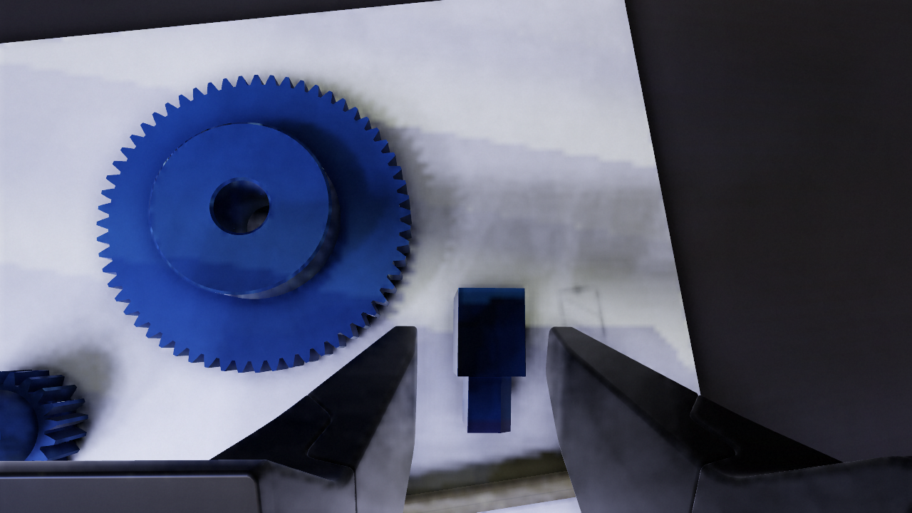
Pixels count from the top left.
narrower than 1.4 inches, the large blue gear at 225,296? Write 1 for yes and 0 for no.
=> 0
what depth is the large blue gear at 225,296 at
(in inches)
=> Approximately 4.5 inches.
